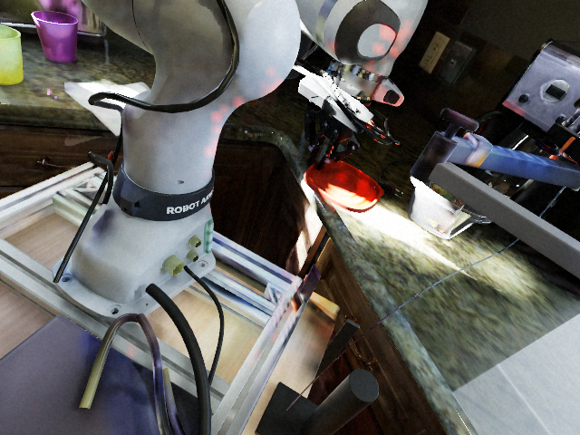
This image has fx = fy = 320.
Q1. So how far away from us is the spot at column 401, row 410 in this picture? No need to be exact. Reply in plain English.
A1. It's 50 cm away.

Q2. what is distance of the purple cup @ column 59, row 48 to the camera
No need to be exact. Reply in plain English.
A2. Looks like 71 cm.

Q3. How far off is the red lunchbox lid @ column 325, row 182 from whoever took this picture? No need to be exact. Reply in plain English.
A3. 68 cm, roughly.

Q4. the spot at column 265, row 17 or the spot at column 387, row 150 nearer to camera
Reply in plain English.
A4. Looks like the spot at column 265, row 17.

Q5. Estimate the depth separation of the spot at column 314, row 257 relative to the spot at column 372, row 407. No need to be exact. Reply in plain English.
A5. 20 cm.

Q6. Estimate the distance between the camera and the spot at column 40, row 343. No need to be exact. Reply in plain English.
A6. 36 cm.

